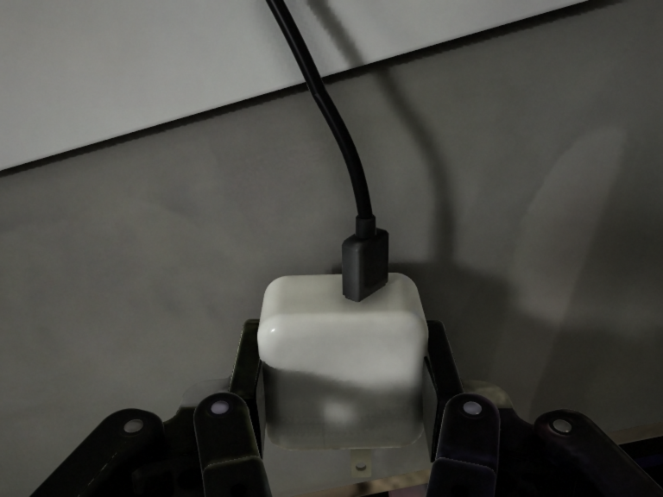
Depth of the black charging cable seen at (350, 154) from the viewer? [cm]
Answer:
Approximately 15.5cm.
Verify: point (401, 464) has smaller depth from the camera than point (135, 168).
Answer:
nope
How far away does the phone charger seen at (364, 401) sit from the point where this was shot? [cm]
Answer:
Maybe 17.0cm.
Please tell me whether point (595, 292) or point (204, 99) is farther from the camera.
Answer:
Looks like point (595, 292).
